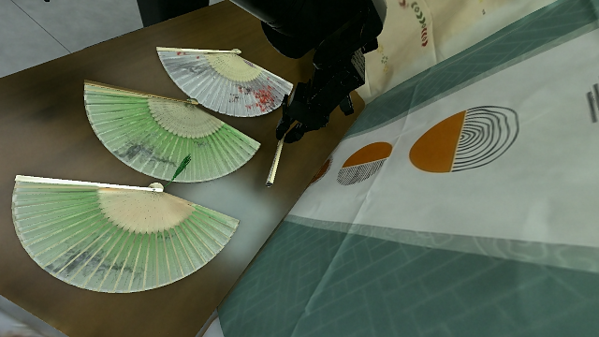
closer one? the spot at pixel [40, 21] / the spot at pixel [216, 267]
the spot at pixel [216, 267]
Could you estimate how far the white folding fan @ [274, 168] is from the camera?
about 45.7 cm
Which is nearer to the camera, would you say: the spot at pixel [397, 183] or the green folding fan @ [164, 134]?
the spot at pixel [397, 183]
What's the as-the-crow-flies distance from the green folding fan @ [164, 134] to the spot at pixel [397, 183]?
about 50.3 cm
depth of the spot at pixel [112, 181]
about 40.1 cm
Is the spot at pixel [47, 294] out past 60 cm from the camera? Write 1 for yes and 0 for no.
0
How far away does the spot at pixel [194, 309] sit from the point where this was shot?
about 40.7 cm
